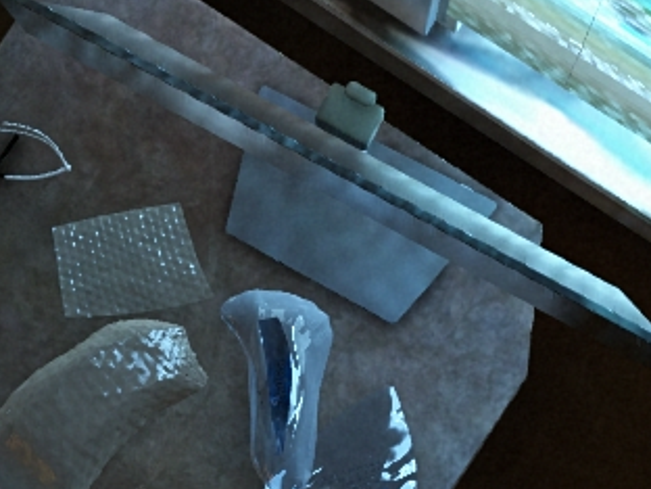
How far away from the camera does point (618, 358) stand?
440.9 cm

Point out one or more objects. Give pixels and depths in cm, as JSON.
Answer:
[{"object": "translucent plastic packaging", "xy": [69, 416], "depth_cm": 378.9}, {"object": "clear wrapper", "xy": [366, 481], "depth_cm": 382.8}, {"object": "monitor", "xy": [380, 253], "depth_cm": 385.7}]

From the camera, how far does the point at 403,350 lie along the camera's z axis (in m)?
3.852

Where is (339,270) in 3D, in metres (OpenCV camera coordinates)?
(0.012, 0.022, 3.854)

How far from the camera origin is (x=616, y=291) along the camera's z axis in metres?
3.557

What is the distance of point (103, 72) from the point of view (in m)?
3.745

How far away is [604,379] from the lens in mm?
4406

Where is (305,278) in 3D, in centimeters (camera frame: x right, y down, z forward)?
(-1.7, 3.0, 385.9)

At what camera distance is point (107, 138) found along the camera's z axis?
3871 mm

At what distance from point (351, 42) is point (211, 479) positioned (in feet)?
2.359

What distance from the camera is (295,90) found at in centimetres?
388.0

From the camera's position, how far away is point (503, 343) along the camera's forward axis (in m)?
3.854
